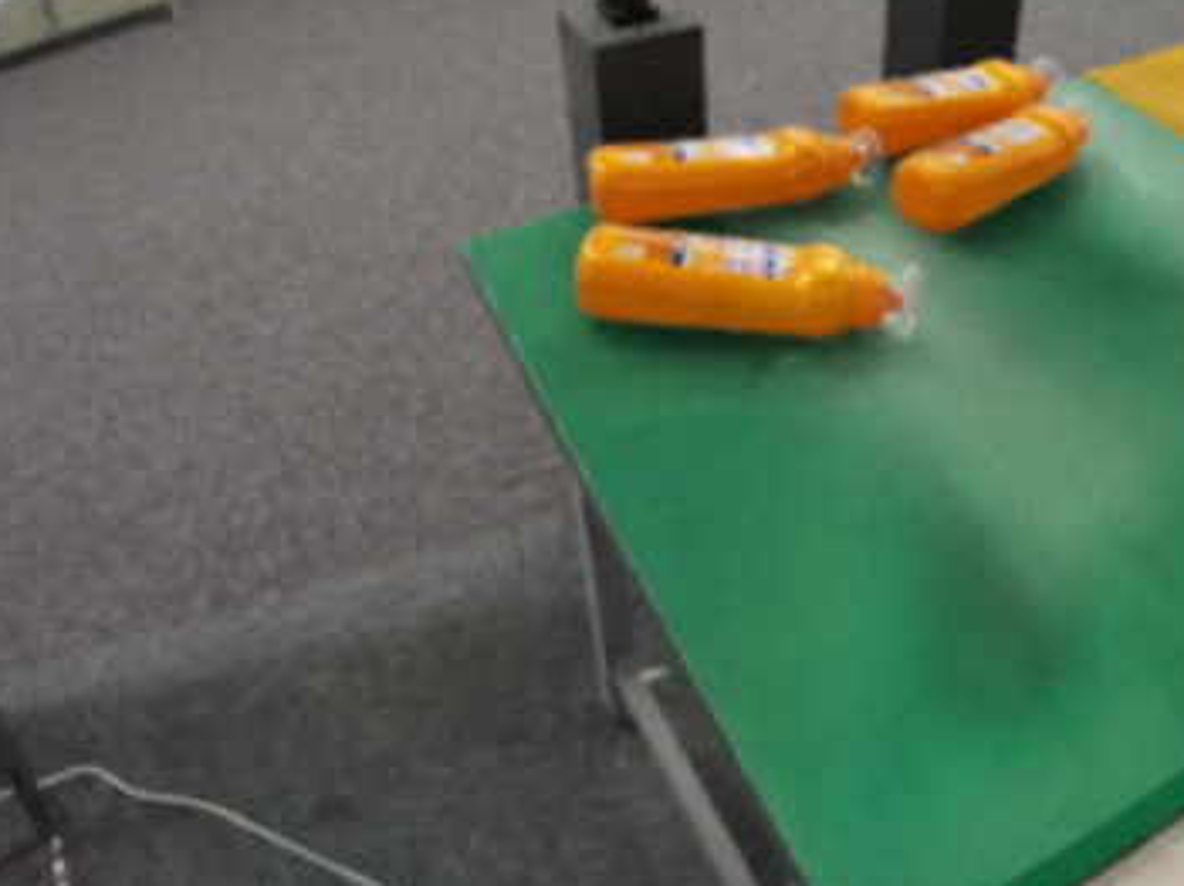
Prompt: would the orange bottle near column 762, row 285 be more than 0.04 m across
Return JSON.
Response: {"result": true}

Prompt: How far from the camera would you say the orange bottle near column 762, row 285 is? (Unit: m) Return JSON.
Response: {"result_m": 0.857}

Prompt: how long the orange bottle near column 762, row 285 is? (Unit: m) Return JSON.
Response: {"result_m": 0.266}

